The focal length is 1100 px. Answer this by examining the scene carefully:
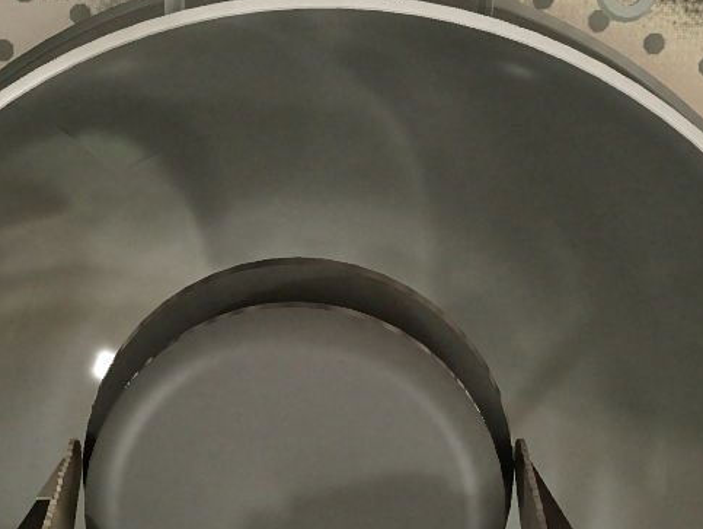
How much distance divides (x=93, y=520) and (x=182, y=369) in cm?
2.1

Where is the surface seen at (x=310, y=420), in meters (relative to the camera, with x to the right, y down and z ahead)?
(-0.005, 0.018, 0.124)

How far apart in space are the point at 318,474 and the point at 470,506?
18 mm

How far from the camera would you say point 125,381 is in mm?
136

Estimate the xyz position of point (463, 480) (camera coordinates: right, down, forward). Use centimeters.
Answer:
(1.3, 2.5, 12.5)

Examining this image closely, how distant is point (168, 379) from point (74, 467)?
2.2cm

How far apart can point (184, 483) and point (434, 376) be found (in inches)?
1.23

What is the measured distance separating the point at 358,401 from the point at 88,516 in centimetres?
3.4

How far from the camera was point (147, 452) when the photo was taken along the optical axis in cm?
12.4

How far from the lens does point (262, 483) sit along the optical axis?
4.96 inches

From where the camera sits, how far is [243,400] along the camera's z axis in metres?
0.124

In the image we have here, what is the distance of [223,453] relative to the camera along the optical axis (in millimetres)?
125

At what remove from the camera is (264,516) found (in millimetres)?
127

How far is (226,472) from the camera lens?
0.125 meters

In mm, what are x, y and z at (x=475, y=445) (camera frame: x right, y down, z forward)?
(14, 20, 125)

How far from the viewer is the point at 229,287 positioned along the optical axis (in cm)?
13.5

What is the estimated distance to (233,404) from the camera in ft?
0.406
